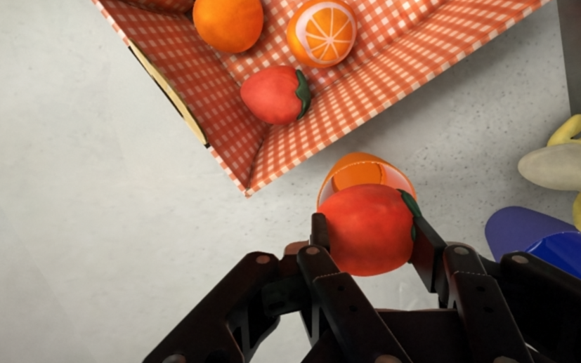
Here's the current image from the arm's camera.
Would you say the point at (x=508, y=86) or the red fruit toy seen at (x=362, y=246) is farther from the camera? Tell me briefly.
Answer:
That would be the point at (x=508, y=86).
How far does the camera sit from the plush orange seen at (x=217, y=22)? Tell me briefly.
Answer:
Estimated at 24.5 centimetres.
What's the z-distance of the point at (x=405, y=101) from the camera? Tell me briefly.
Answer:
Roughly 30.1 centimetres from the viewpoint.
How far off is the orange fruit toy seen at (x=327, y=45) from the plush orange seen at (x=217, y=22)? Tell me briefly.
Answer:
~8.6 centimetres
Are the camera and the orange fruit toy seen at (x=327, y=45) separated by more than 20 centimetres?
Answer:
yes
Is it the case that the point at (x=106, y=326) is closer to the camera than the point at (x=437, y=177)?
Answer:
no
